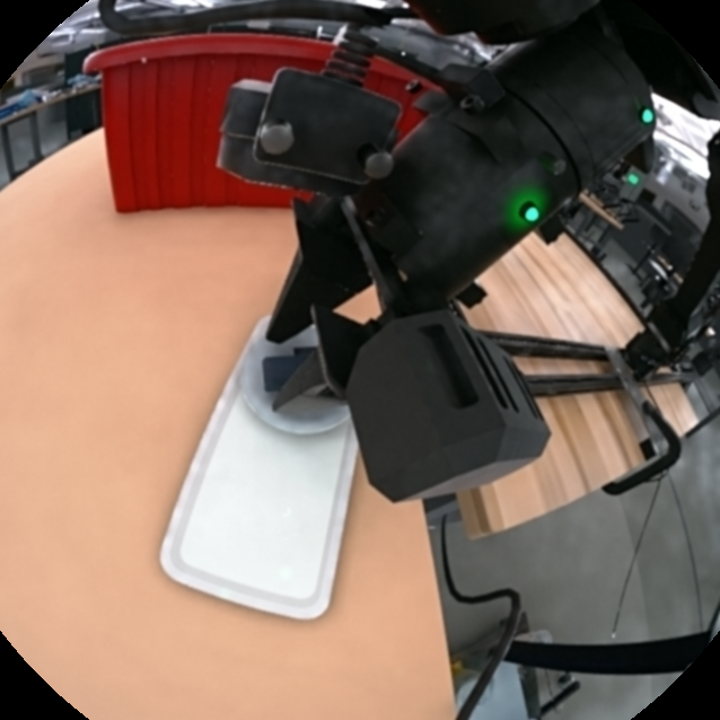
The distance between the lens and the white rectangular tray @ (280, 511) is 13.6 cm.
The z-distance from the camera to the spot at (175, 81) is 17.3 cm.
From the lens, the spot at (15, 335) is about 14.2 cm away.
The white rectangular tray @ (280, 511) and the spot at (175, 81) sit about 37.0 cm from each other.
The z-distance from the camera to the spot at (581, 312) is 48.4 cm.
